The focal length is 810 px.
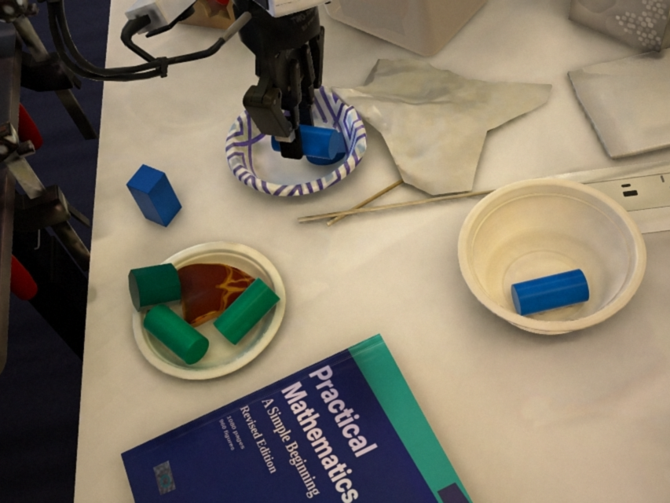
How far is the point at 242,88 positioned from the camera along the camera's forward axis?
940 mm

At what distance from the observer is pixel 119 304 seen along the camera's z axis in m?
0.795

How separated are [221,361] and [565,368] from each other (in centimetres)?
30.4

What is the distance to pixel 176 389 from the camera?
28.89 inches

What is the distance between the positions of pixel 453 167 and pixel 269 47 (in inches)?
9.42

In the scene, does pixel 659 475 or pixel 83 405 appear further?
pixel 83 405

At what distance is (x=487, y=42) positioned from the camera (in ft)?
3.029

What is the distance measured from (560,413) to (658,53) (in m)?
0.426

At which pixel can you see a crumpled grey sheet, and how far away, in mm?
(450,105), 863 mm

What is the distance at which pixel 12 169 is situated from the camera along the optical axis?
716 millimetres

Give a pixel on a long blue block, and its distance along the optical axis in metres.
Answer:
[317,146], 0.767 metres

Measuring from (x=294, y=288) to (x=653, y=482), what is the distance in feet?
1.150

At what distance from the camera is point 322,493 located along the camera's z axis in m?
0.617

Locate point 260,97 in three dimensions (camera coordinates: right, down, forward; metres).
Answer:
(-0.064, -0.131, 0.686)

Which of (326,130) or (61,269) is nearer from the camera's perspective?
(326,130)

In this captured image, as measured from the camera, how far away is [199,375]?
0.719 m

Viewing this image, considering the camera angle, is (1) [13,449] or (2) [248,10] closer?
(2) [248,10]

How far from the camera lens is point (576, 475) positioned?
2.106 ft

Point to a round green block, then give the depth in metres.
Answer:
[175, 329], 0.729 metres

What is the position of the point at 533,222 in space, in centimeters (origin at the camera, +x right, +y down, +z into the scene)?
(18.4, -2.7, 75.1)
